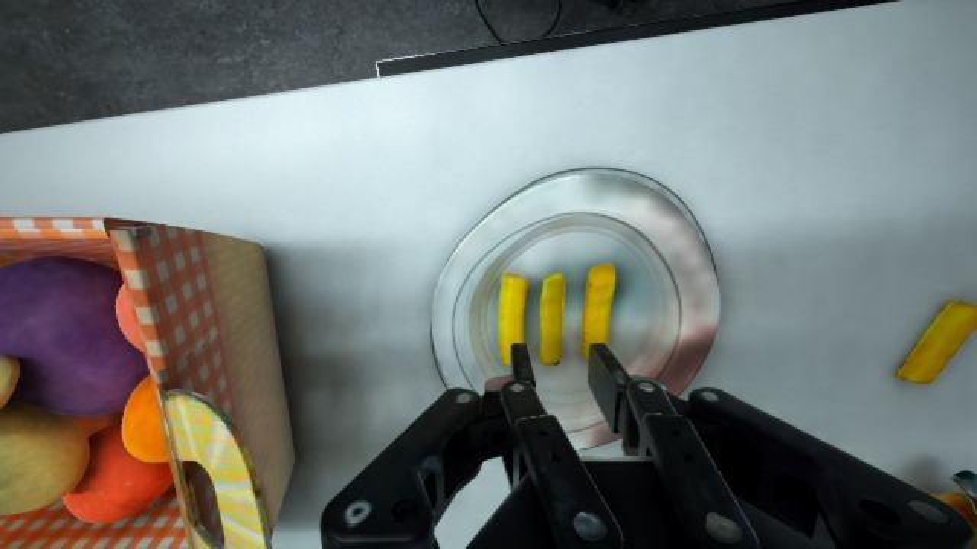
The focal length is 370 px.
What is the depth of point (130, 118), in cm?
18.8
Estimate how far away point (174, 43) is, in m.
0.95
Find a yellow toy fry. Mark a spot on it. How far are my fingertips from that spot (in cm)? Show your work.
Where the fingertips would meet: pixel (556, 362), depth ≈ 17.2 cm
Yellow toy fry: pixel (548, 339), depth ≈ 20.9 cm
Forward = object depth − fingertip depth = 20.9 − 17.2 = 3.7 cm
Right of the fingertips ≈ 0.3 cm
Down from the fingertips ≈ -0.4 cm
Total distance = √(forward² + right² + down²) = √(3.7² + 0.3² + (-0.4)²) = 3.7 cm
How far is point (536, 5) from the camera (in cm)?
94.8
